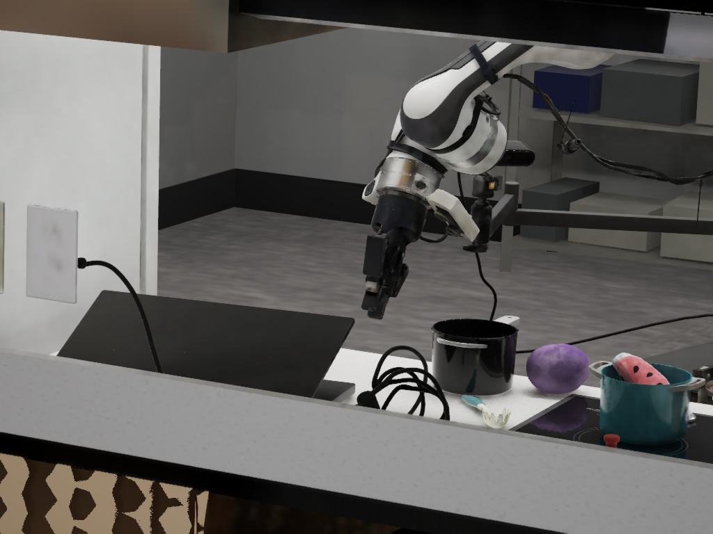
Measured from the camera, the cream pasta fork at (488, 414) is 3.41 m away.
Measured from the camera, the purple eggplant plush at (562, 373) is 3.53 m away.
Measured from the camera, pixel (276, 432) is 3.10 m away.
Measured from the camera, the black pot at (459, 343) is 3.50 m away.
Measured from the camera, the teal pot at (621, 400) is 3.30 m away.
